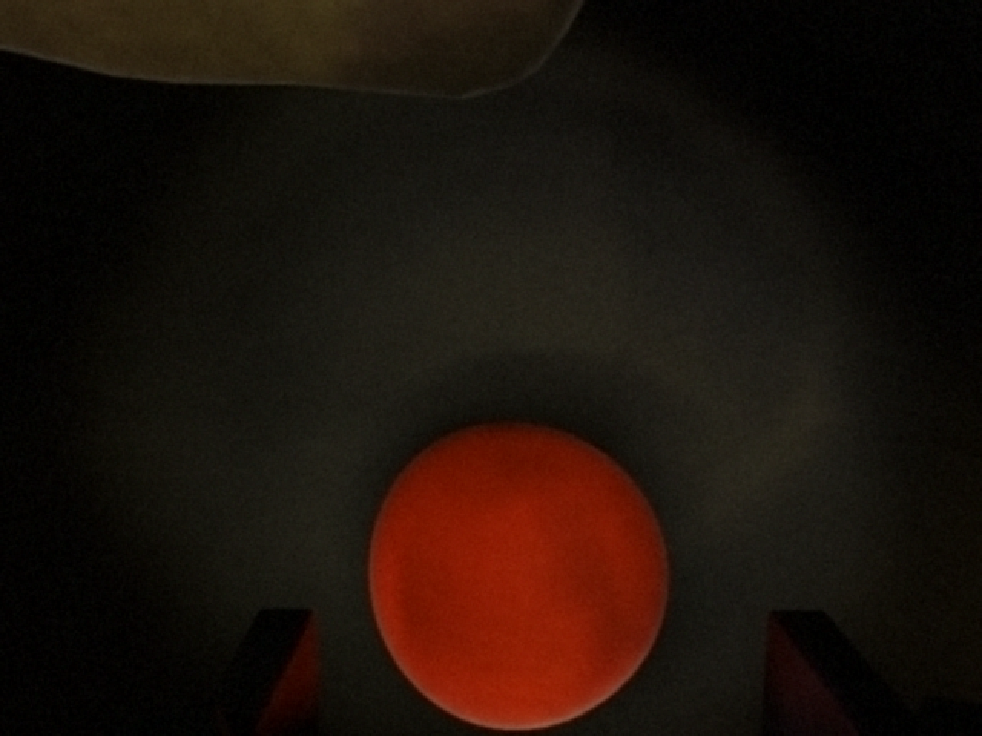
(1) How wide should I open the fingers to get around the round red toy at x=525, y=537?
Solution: 4.4 cm.
